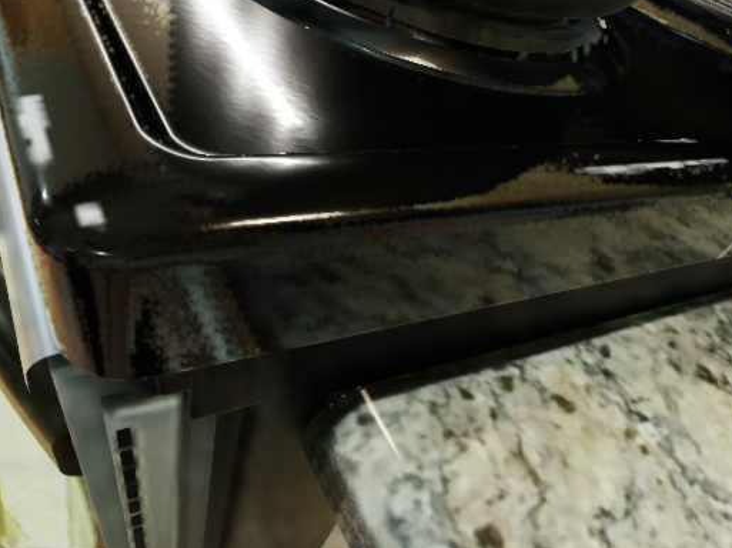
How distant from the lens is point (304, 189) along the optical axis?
0.099 m

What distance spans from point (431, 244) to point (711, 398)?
0.139 metres

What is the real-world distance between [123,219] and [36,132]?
0.025m

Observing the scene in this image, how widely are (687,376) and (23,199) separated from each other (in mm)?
204

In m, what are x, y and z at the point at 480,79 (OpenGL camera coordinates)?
(0.032, 0.053, -0.170)

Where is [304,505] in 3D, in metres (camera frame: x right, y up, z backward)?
(-0.026, -0.099, -0.207)

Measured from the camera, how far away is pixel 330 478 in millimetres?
137

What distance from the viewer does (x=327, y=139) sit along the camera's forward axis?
0.411 feet

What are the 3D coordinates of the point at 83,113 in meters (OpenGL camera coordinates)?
(-0.049, 0.026, -0.097)

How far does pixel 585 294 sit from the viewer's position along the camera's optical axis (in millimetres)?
180

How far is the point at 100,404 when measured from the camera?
113 millimetres

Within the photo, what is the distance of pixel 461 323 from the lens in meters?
0.154

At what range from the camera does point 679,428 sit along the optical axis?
0.169m

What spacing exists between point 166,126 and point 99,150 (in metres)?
0.023

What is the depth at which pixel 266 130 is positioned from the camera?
121 mm

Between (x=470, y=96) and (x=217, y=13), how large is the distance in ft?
0.236

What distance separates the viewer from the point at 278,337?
0.107m
